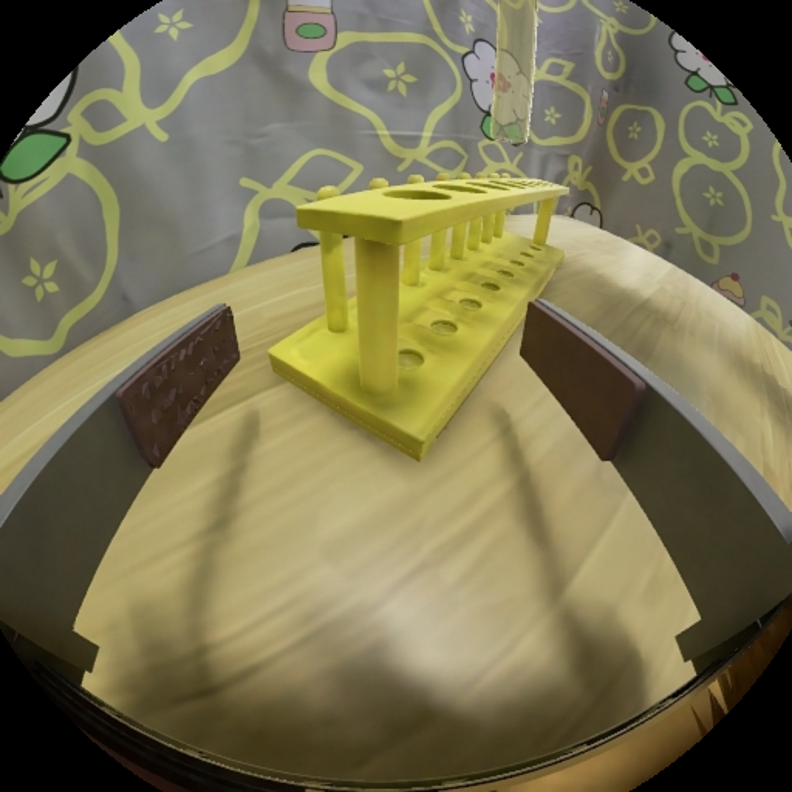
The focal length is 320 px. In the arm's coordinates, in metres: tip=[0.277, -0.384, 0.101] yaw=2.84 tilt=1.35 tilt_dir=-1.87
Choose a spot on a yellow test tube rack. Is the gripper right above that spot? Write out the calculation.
Yellow test tube rack: at (429, 341)
Where the gripper would land: (381, 392)
Offset right in the picture ≈ 0.021 m
Offset up in the picture ≈ 0.033 m
Picture right, in the arm's axes = (cos(yaw), sin(yaw)) = (cos(2.84), sin(2.84)) = (-0.955, 0.297)
Picture up, in the arm's axes = (-sin(yaw), cos(yaw)) = (-0.297, -0.955)
Move = offset right × picture right + offset up × picture up = 0.021 × (-0.955, 0.297) + 0.033 × (-0.297, -0.955) = (-0.030, -0.025) m
New position = tip + move = (0.277, -0.384) + (-0.030, -0.025) = (0.247, -0.409) m
Distance to move = √((-0.030)² + (-0.025)²) = 0.039 m
Lined up (within 0.02 m)? 0.039 ≥ 0.02, so no
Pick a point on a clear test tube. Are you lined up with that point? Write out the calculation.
Clear test tube: at (515, 64)
Where the gripper would land: (381, 392)
Offset right in the picture ≈ 0.062 m
Offset up in the picture ≈ 0.081 m
Picture right, in the arm's axes = (cos(yaw), sin(yaw)) = (cos(2.84), sin(2.84)) = (-0.955, 0.297)
Picture up, in the arm's axes = (-sin(yaw), cos(yaw)) = (-0.297, -0.955)
Move = offset right × picture right + offset up × picture up = 0.062 × (-0.955, 0.297) + 0.081 × (-0.297, -0.955) = (-0.083, -0.059) m
New position = tip + move = (0.277, -0.384) + (-0.083, -0.059) = (0.194, -0.443) m
Distance to move = √((-0.083)² + (-0.059)²) = 0.102 m
Lined up (within 0.02 m)? 0.102 ≥ 0.02, so no
